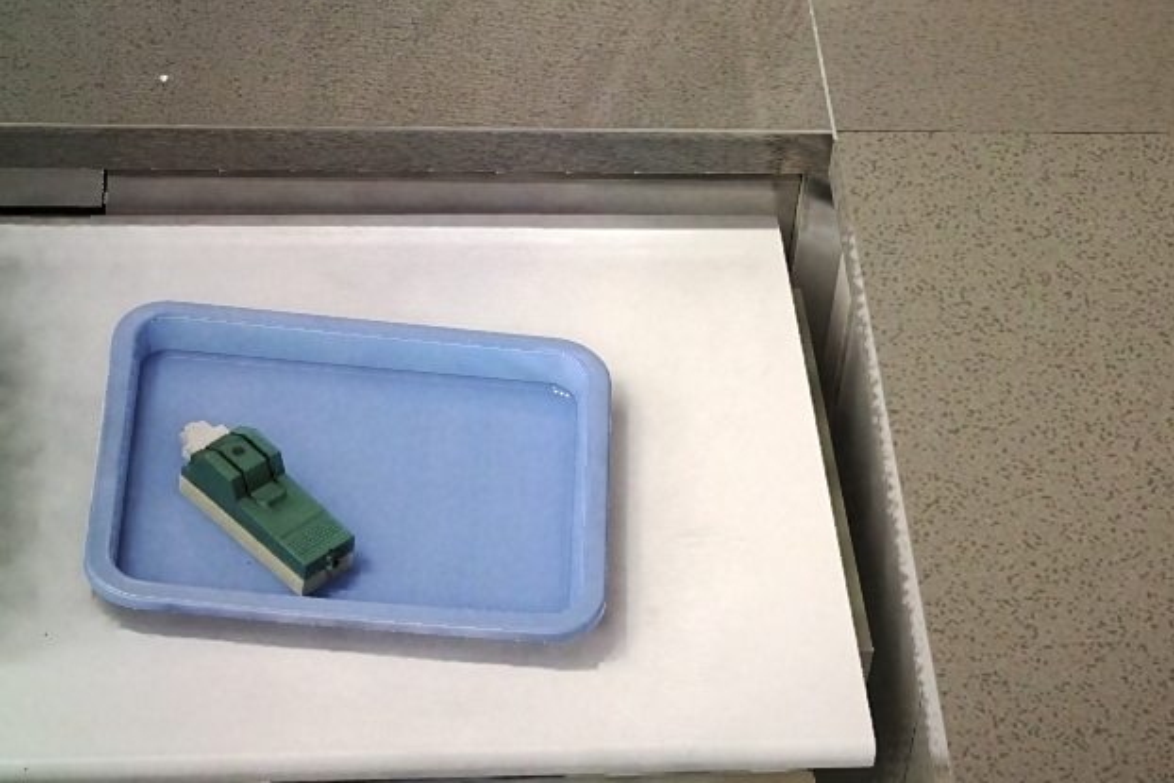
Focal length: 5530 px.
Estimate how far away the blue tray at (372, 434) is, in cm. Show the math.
Actual span ≈ 32.5 cm
Edge pixels: (96, 449), (609, 498)
Apparent span = sqrt((609 - 96)^2 + (498 - 449)^2) = 515 px
Distance from the camera = focal length * actual span / apparent span = 5530 * 32.5 / 515 = 349.0 cm
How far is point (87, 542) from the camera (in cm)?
342.8
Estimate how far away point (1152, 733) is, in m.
3.347
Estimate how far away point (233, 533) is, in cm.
348.5
